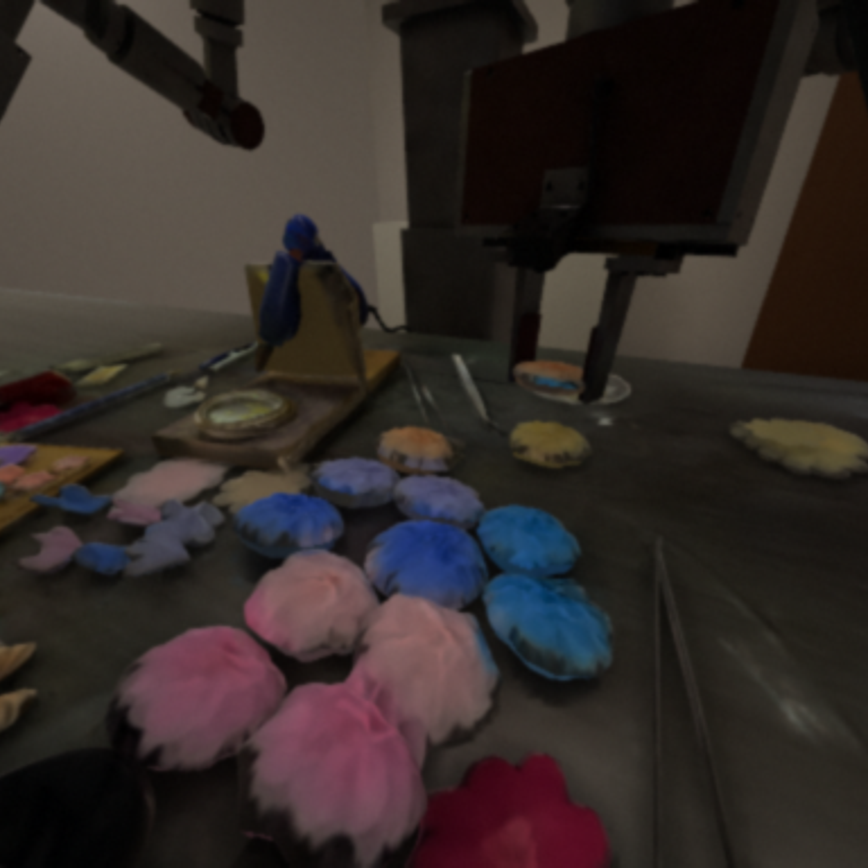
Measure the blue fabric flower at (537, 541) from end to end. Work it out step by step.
Physical size ~ 4.3 cm
Edge pixels: (481, 541), (575, 541)
Size in pixels = 575 - 481 = 94 px
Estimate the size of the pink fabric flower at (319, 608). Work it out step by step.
Physical size ~ 4.2 cm
Edge pixels: (264, 576), (358, 630)
Size in pixels = sqrt((358 - 264)**2 + (630 - 576)**2) = 108 px
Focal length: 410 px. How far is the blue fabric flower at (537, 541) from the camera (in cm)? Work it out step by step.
Distance = focal length * physical size / size in pixels = 410 * 4.3 / 94 = 18.8 cm
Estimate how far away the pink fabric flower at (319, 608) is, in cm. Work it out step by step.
Distance = focal length * physical size / size in pixels = 410 * 4.2 / 108 = 15.9 cm
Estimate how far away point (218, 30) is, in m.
0.679
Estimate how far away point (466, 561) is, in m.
0.176
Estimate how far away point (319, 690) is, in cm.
12.3
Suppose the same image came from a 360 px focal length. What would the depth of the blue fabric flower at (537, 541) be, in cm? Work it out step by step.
Distance = focal length * physical size / size in pixels = 360 * 4.3 / 94 = 16.5 cm
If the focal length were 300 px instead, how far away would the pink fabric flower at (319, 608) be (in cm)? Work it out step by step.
Distance = focal length * physical size / size in pixels = 300 * 4.2 / 108 = 11.7 cm
